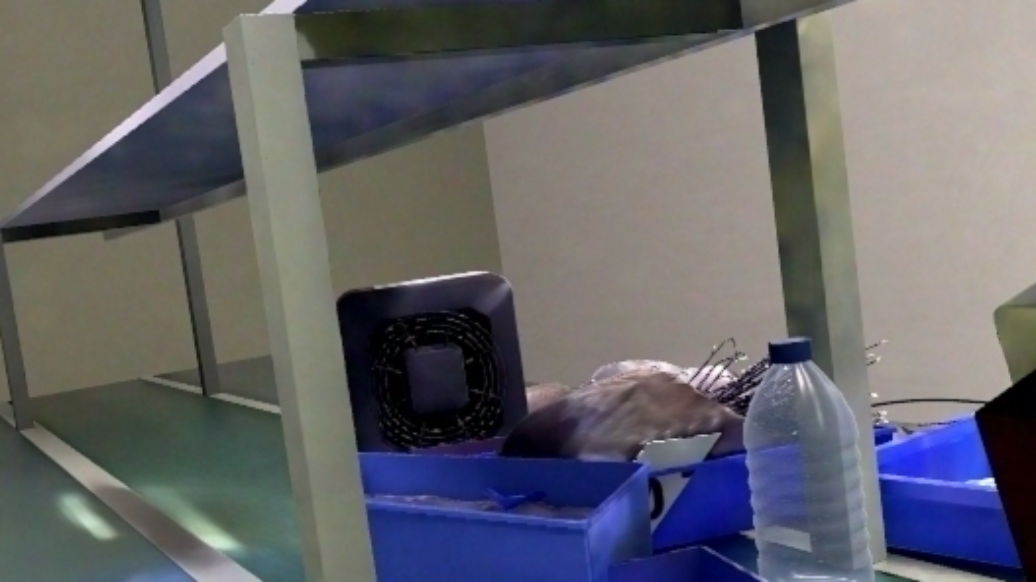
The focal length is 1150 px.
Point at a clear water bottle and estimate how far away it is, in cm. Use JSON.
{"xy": [793, 553], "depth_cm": 82.7}
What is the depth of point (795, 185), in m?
0.887
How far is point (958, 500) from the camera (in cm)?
85.9
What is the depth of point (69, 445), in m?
2.257
